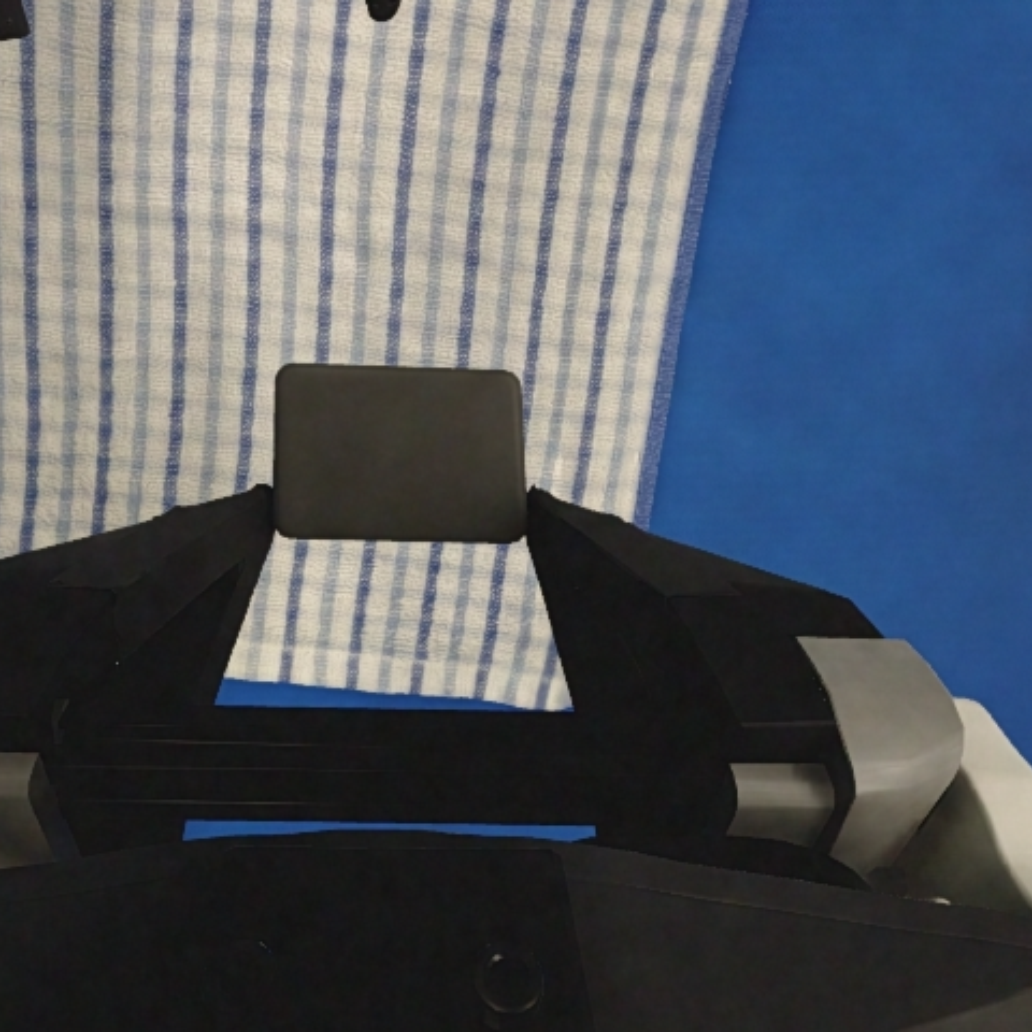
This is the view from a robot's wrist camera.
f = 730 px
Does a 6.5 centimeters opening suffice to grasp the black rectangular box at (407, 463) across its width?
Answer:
yes
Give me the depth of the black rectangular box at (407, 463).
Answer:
approx. 15.6 centimeters
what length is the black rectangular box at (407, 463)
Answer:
approx. 5.4 centimeters
